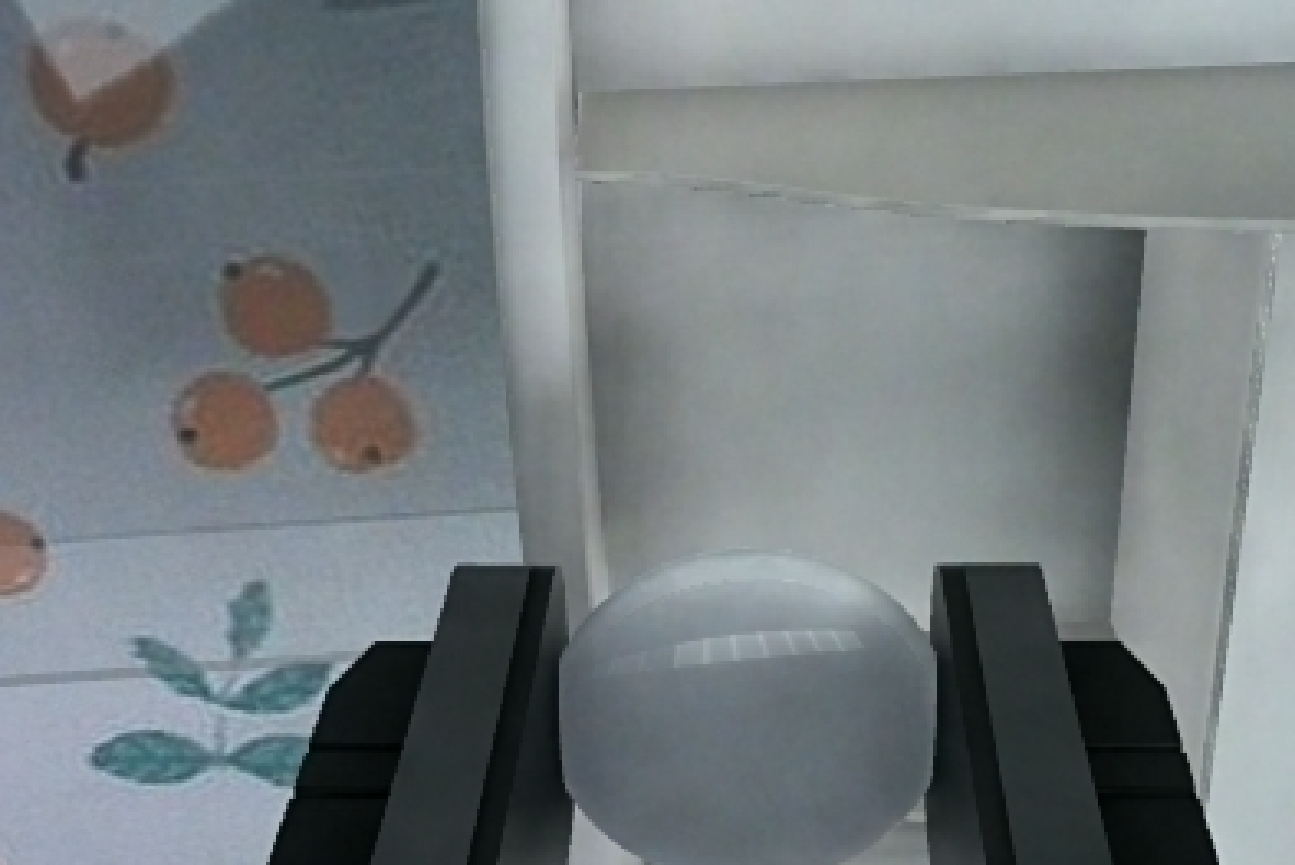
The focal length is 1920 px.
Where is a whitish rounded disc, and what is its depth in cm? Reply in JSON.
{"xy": [803, 682], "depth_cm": 12.3}
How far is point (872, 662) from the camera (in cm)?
12.3
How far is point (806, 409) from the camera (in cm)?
18.2
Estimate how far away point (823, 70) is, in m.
0.166
